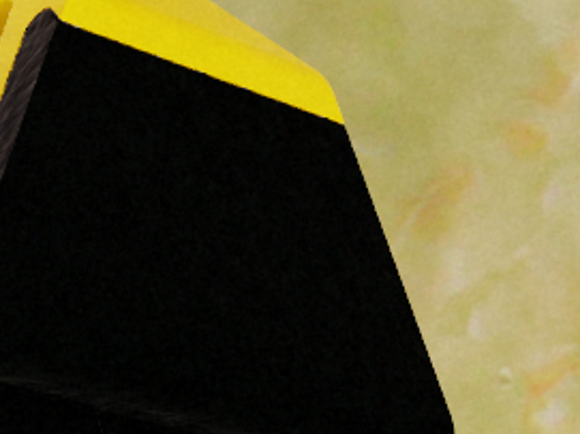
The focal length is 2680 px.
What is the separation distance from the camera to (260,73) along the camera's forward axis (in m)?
0.260

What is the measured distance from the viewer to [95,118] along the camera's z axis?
24.2cm

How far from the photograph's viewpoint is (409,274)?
475 millimetres

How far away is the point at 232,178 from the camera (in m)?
0.252

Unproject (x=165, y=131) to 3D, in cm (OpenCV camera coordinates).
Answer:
(-1.1, -0.8, 24.8)

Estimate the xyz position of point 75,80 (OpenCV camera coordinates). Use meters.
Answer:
(-0.019, -0.012, 0.242)

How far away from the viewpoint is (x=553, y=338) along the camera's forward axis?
474 millimetres

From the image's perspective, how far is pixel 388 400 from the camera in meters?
0.256

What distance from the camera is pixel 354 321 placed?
0.257 m

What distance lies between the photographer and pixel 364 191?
265 millimetres

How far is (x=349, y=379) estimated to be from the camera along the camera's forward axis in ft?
0.831

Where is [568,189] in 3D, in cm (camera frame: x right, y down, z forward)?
(5.0, -0.5, 48.6)
